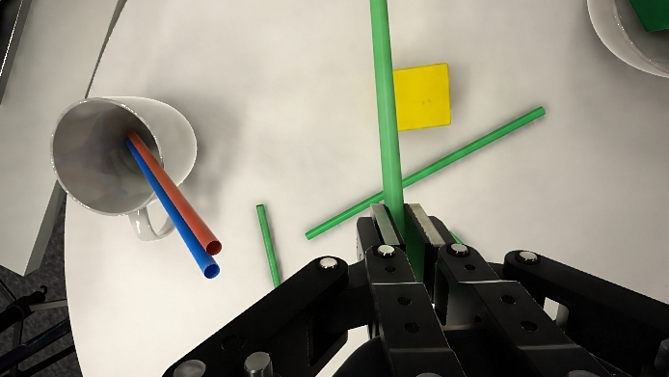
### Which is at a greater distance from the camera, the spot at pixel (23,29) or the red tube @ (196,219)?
Looks like the spot at pixel (23,29).

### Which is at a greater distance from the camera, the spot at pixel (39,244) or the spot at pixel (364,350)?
Looks like the spot at pixel (39,244).

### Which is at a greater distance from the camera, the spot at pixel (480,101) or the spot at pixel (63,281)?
Looks like the spot at pixel (63,281).

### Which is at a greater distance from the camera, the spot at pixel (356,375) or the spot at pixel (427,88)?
Looks like the spot at pixel (427,88).

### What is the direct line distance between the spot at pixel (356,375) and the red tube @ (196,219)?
They're about 15.7 cm apart.

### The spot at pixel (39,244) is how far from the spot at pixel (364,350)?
They're about 49.5 cm apart.

